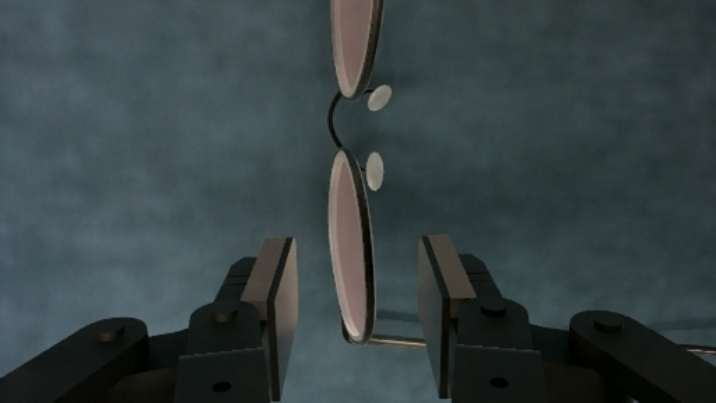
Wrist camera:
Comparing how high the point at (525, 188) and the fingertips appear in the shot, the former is higher.
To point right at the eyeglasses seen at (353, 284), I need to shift 0.1 cm left and 0.7 cm down.
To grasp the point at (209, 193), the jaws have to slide left.
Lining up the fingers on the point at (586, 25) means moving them 6.6 cm right and 5.7 cm up.
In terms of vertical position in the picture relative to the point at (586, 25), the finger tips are further down.
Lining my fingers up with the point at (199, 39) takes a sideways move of 4.5 cm left.
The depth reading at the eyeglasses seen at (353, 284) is 17.0 cm.
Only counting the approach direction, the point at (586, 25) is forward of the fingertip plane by 5.3 cm.
